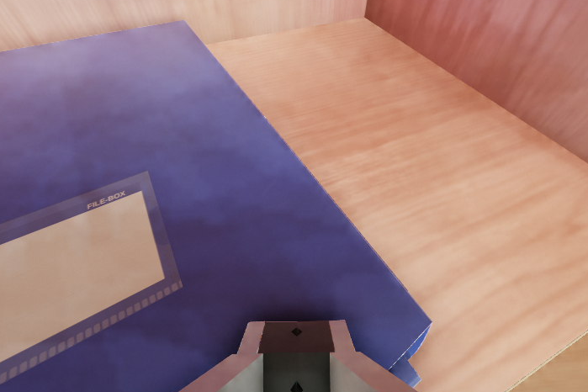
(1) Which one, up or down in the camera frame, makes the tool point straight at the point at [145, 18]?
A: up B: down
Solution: A
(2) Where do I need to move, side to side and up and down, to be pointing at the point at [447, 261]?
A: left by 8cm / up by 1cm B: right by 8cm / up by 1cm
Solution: B
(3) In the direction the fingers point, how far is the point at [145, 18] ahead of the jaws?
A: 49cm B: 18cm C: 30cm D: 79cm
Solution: B
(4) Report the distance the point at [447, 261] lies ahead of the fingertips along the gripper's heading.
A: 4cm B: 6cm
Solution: B
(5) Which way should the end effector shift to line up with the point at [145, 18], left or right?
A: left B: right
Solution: A
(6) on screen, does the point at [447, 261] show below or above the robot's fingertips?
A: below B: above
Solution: B
